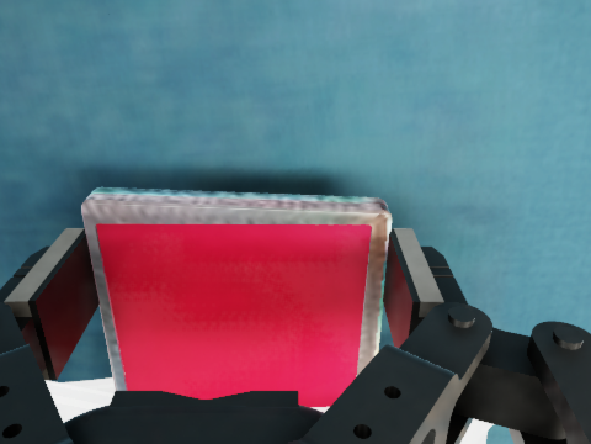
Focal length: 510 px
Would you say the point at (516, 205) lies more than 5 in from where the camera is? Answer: yes
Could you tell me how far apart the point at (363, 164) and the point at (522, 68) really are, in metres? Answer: 0.054
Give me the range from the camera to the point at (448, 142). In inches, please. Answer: 6.3
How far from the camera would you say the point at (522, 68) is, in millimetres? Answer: 151
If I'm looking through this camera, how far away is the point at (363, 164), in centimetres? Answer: 16.3
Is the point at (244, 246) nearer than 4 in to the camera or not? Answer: no
